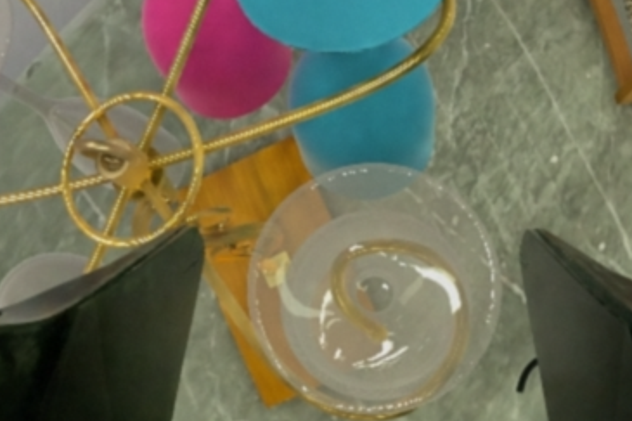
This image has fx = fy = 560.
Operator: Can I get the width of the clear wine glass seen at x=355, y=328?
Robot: 69 millimeters
